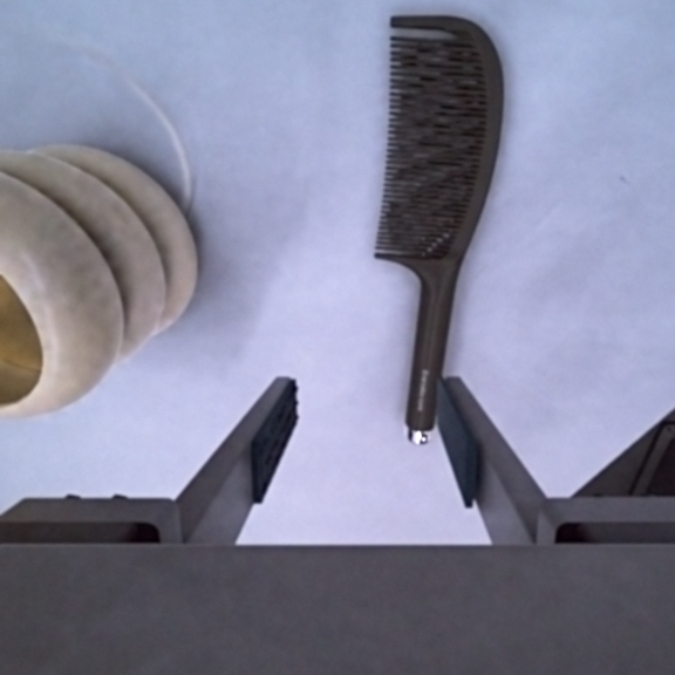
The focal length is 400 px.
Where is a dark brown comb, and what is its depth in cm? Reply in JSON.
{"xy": [437, 311], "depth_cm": 20.9}
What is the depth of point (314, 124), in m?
0.19
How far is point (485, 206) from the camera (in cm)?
20.3
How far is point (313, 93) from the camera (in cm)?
18.8
